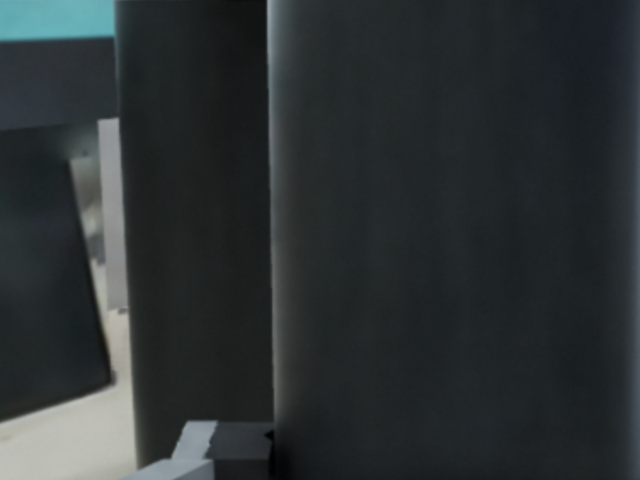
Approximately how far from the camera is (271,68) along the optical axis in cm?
14.3

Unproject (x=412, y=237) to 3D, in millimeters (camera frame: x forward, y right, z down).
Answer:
(126, 12, 0)

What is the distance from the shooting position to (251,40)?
0.902 ft

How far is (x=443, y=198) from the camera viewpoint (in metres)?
0.124

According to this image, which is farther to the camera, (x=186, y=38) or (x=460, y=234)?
(x=186, y=38)

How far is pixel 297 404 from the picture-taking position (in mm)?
145

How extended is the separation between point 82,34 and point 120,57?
0.221ft

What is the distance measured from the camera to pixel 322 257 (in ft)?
0.442

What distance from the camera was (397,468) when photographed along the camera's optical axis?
0.439 ft

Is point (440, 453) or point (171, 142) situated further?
point (171, 142)

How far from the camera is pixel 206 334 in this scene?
29.4 cm

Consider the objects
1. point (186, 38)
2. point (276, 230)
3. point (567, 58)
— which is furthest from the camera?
point (186, 38)

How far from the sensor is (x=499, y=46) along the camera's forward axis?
11.8 centimetres

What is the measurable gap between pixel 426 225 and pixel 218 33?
16.2 centimetres

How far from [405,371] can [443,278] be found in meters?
0.014

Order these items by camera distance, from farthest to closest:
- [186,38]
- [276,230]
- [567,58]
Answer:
1. [186,38]
2. [276,230]
3. [567,58]

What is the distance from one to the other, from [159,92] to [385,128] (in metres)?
0.166

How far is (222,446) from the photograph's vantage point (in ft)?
0.505

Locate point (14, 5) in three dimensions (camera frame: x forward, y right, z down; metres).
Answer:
(0.331, -0.100, -0.077)

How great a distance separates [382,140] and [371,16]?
0.050ft

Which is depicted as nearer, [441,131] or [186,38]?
[441,131]

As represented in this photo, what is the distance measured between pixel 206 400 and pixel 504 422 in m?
0.181

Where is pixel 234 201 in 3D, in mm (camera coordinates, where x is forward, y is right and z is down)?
(285, -24, -11)
